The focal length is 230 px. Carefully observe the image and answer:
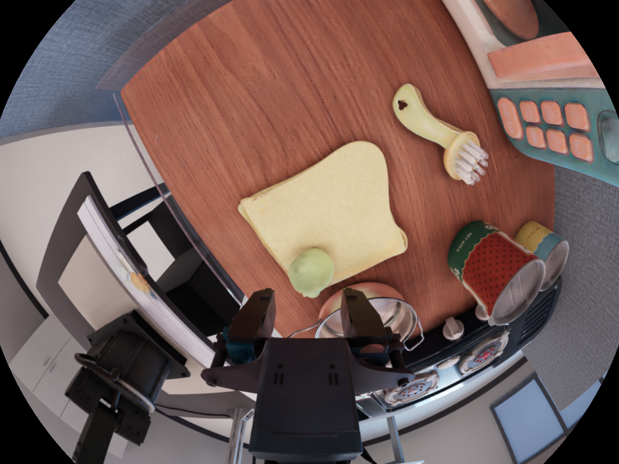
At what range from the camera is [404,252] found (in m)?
0.19

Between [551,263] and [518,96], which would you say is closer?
[518,96]

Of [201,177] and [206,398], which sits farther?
[206,398]

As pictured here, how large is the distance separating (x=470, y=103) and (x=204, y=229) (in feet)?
0.84

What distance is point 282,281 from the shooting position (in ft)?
0.67

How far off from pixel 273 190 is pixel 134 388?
0.848 feet

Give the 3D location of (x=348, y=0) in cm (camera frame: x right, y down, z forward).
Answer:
(3.0, -17.7, 10.7)

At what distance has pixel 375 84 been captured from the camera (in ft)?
0.45

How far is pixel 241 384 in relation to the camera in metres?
0.09

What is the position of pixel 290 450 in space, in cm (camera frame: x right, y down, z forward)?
(-0.4, 5.3, 3.7)

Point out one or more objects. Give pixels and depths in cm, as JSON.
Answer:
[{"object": "yellow brush", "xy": [413, 118], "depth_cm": 13.8}, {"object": "pale yellow slab", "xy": [317, 196], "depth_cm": 16.3}, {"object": "red tomato can", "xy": [493, 285], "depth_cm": 12.8}, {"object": "green toy vegetable", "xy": [317, 270], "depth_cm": 15.8}]

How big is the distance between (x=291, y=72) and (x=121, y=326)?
0.34 metres

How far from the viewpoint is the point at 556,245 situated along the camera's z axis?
0.435 feet

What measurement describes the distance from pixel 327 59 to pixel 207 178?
12.9 cm

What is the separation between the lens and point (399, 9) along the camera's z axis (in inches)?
4.22

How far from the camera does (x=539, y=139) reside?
0.325ft

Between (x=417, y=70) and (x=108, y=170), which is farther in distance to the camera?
(x=108, y=170)

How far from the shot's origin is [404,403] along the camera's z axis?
260mm
